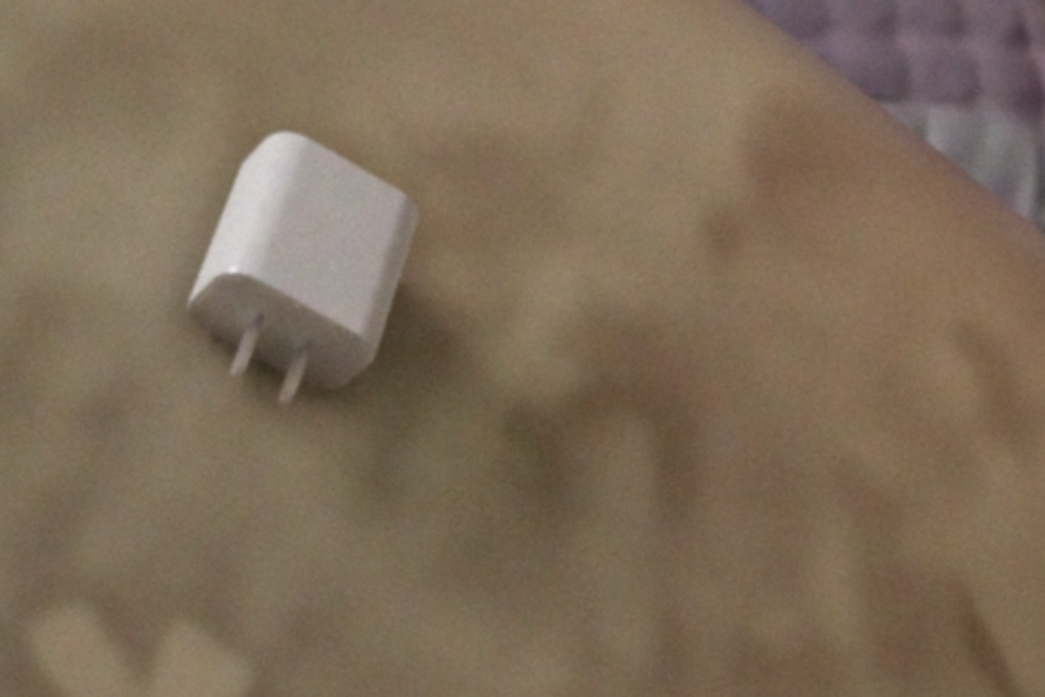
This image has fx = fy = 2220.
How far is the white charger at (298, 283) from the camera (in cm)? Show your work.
Real span ≈ 5.0 cm
Endpoints: (268, 362), (346, 160)
Span in pixels = √((346 - 268)² + (362 - 160)²) = 217 px
Distance from the camera = focal length · real span / span in pixels = 2220 · 5.0 / 217 = 51.2 cm
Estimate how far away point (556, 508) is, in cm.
53.3
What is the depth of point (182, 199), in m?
0.53
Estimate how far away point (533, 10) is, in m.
0.62
